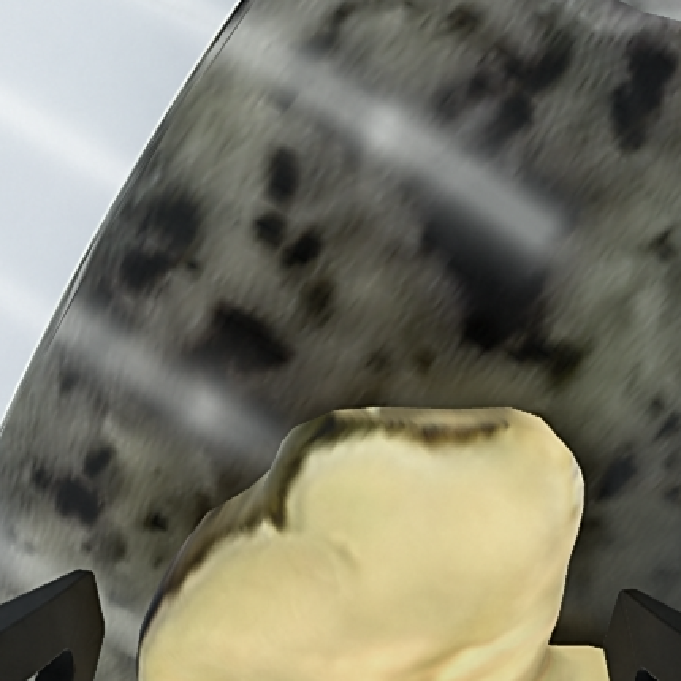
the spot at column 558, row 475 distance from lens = 9.2 cm
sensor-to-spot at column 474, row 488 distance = 9.1 cm
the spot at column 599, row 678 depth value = 11.2 cm
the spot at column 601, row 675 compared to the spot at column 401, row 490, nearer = the spot at column 401, row 490
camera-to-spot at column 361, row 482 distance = 9.2 cm
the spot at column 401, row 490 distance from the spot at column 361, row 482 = 0.5 cm
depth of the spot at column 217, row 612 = 9.4 cm
